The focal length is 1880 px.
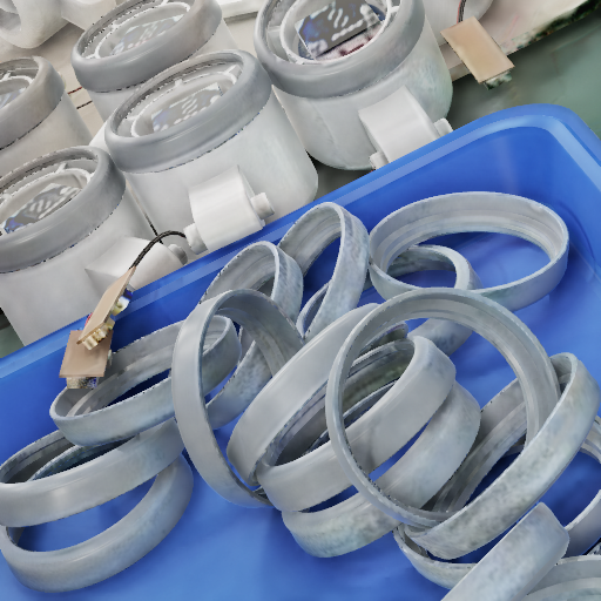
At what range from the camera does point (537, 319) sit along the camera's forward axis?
1.768ft

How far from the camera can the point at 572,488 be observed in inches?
18.54

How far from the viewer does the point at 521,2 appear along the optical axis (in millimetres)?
698

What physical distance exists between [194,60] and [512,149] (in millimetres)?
126

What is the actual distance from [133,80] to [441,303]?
24.4 cm

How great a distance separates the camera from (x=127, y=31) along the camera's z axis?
71.8 cm

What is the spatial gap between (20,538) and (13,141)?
18.0 centimetres

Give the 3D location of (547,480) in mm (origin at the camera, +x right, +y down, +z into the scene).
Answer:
(57, 41, 432)

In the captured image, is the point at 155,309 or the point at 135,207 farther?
the point at 135,207

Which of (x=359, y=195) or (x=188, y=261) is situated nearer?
(x=359, y=195)

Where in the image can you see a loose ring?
(540, 218)

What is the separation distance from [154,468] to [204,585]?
4.2 centimetres

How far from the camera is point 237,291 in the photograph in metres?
0.508

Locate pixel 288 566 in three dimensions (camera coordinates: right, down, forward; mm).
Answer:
(-3, 70, 495)

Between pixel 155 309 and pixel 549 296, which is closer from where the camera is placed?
pixel 549 296

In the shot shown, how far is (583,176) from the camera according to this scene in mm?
548

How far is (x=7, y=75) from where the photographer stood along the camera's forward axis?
0.725 meters

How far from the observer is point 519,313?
0.545 meters
